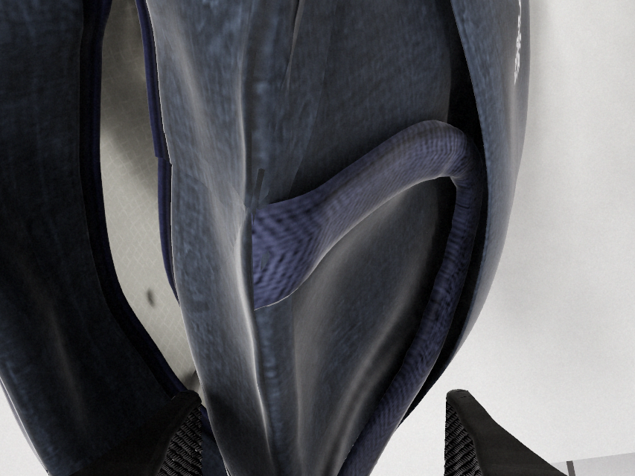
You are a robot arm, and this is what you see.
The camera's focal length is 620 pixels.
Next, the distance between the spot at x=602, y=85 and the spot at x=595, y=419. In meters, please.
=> My estimate is 0.240 m.
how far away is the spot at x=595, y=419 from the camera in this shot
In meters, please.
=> Somewhere near 0.401 m.
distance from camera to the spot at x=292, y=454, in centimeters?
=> Depth: 13.9 cm.
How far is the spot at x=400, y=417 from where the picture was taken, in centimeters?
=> 19.4 cm from the camera.
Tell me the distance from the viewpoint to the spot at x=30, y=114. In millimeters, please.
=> 134 mm.
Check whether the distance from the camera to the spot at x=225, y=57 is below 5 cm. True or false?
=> False.
